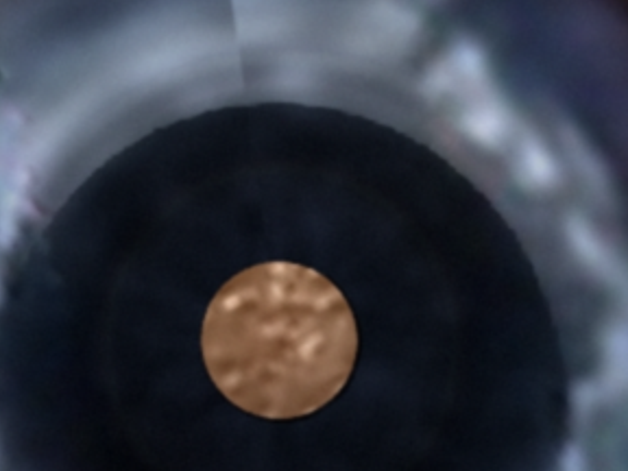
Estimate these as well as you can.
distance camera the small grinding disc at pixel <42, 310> About 0.094 m
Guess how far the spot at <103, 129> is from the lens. About 0.094 m
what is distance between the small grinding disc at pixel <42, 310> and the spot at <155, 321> About 0.011 m
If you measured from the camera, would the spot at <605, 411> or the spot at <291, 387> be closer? The spot at <605, 411>
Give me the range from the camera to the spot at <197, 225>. About 0.100 m
